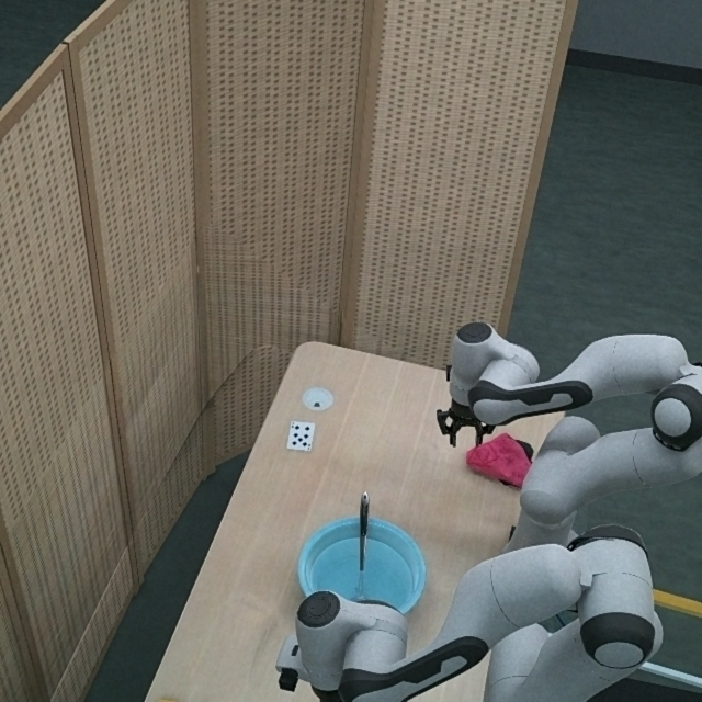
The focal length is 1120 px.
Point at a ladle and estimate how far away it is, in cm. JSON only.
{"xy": [364, 519], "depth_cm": 239.6}
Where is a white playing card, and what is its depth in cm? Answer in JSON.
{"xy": [295, 437], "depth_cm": 268.5}
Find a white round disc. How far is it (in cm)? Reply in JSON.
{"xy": [313, 399], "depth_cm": 277.4}
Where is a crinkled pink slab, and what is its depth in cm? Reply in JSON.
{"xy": [517, 463], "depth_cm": 263.0}
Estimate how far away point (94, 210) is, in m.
2.248
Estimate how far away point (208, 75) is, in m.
2.574
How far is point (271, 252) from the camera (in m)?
3.056
